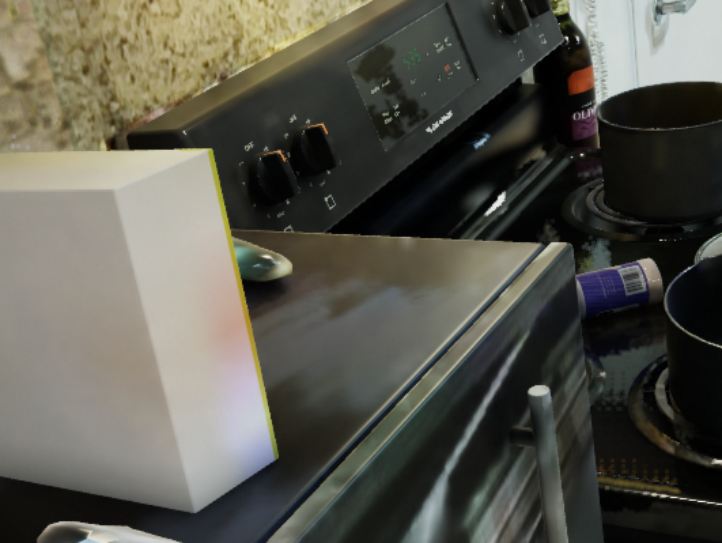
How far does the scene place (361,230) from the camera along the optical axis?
1.31 metres

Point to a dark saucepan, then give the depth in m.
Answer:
(699, 162), 1.374 m

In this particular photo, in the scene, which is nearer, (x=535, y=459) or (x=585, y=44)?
(x=535, y=459)

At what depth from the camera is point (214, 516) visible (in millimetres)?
615

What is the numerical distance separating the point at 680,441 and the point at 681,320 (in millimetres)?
104

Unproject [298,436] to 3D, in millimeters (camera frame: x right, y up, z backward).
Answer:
(-33, -87, -673)

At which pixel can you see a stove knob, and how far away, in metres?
(310, 147), 1.142 metres

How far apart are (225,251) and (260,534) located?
0.13 m

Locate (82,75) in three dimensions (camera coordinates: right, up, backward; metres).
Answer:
(-0.225, 0.158, -1.035)

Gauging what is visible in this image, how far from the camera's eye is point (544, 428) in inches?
30.08

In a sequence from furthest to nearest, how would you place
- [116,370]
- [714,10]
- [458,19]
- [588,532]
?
[714,10] > [458,19] > [588,532] > [116,370]

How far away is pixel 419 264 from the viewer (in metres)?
0.86

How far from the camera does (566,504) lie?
0.87m

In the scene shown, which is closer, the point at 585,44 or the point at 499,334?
the point at 499,334

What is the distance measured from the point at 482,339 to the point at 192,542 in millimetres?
226

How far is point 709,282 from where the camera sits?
3.604 ft

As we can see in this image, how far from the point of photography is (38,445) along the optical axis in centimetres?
65.5

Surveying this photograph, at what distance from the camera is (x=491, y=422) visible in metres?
0.76

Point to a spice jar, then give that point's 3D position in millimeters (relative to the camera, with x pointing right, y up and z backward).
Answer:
[623, 287], at (254, -16, -1234)

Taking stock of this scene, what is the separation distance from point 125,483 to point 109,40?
52.7 cm
